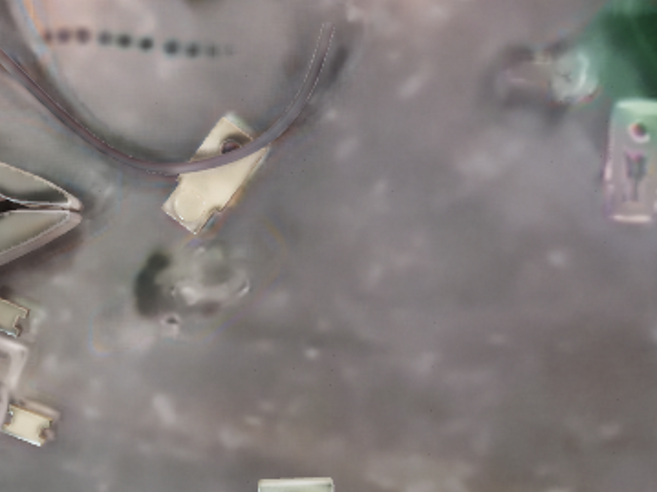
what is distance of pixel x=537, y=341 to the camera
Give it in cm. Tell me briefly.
Approximately 12.0 centimetres.
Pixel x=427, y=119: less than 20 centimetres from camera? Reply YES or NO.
YES
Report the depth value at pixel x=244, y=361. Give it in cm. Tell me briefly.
11.6 centimetres, roughly.
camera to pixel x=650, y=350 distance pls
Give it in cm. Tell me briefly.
12.2 centimetres from the camera.
